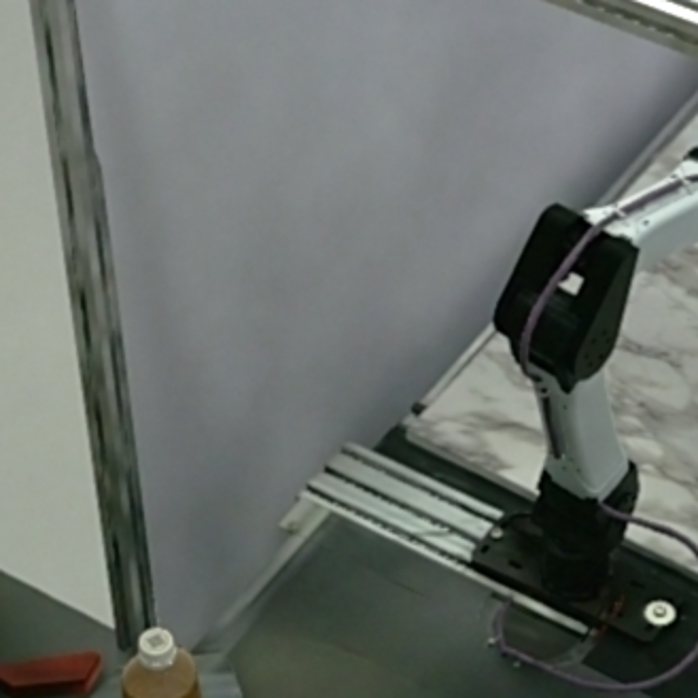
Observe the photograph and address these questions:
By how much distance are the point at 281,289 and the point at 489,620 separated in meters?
0.380

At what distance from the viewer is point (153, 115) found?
8.365 feet

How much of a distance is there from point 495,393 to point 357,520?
21.5cm

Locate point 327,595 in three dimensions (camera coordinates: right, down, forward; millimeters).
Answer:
(-20, 235, 2968)

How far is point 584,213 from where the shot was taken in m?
2.667

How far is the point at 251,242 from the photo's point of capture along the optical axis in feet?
9.122

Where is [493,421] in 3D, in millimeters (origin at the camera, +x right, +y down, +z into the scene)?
(145, 72, 3117)

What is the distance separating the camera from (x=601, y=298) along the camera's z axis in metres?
2.621

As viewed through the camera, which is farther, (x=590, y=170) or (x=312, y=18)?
(x=590, y=170)

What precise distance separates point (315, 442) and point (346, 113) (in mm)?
377

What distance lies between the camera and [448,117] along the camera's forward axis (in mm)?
3023

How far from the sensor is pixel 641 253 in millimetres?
2671

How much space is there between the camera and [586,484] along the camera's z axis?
2818 millimetres

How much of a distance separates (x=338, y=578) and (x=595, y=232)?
0.529 m

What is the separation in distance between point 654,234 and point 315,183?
33.9 cm

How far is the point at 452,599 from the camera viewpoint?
2958 millimetres

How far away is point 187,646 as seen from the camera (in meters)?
2.993

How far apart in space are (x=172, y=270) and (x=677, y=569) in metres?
0.625

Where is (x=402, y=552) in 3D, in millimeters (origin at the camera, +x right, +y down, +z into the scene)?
(51, 197, 3000)

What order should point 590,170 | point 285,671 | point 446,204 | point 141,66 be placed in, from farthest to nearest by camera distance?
point 590,170 > point 446,204 > point 285,671 > point 141,66

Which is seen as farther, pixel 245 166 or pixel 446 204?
pixel 446 204

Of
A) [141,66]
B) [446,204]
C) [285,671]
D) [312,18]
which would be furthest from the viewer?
[446,204]
